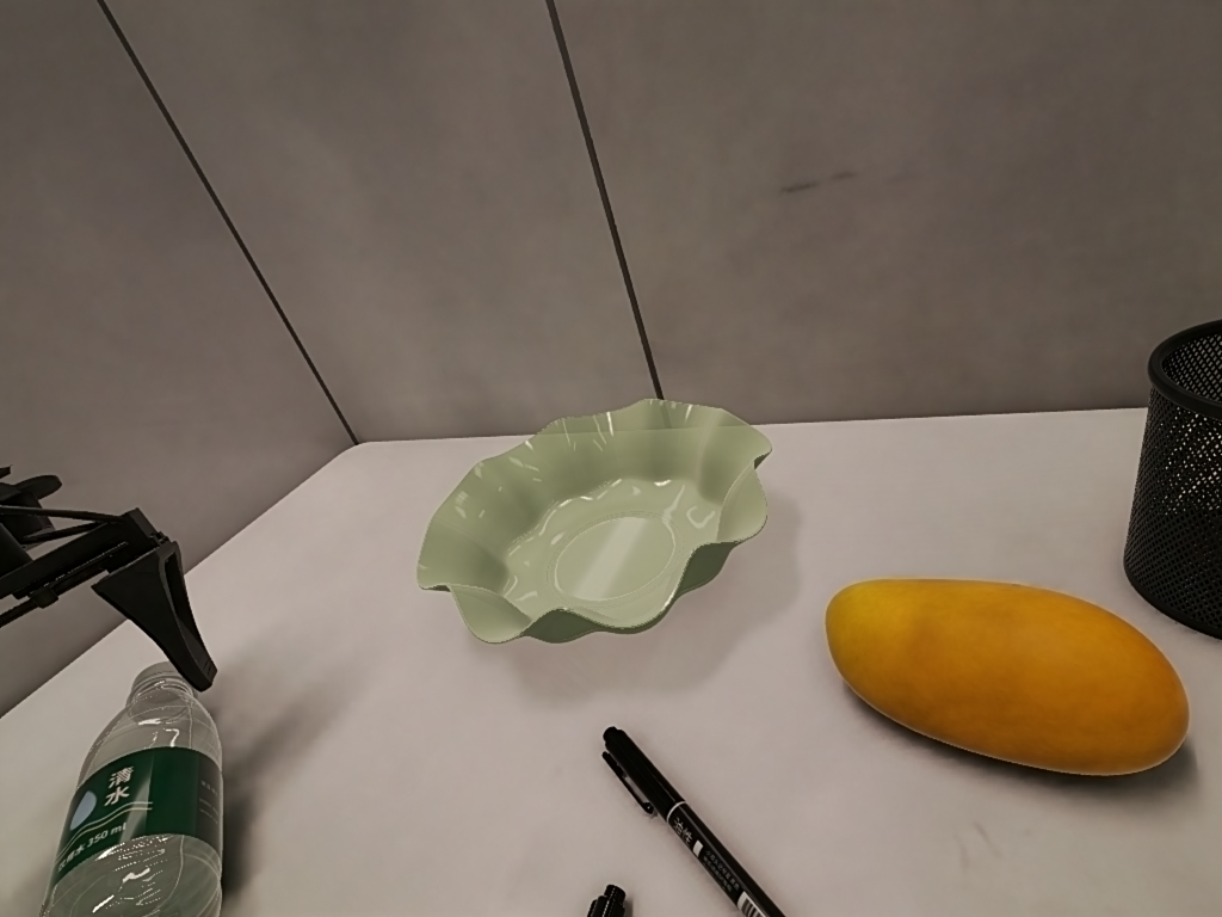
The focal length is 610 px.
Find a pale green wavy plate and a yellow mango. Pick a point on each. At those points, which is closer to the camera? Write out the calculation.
Pale green wavy plate: at (543, 555), depth: about 41.1 cm
Yellow mango: at (1028, 684), depth: about 20.4 cm
Depths: 20.4 < 41.1
Closer to the camera: yellow mango
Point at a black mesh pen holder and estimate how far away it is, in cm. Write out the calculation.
Location: (1189, 564)
Edges: (1172, 335), (1172, 619)
Span in pixels = 619 - 335 = 284 px
True span: about 11.6 cm
Depth = focal length * true span / span in pixels = 610 * 11.6 / 284 = 24.9 cm
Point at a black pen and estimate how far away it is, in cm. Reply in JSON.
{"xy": [679, 814], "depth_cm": 23.5}
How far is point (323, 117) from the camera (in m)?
0.49
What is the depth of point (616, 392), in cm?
52.4
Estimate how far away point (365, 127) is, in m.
0.47
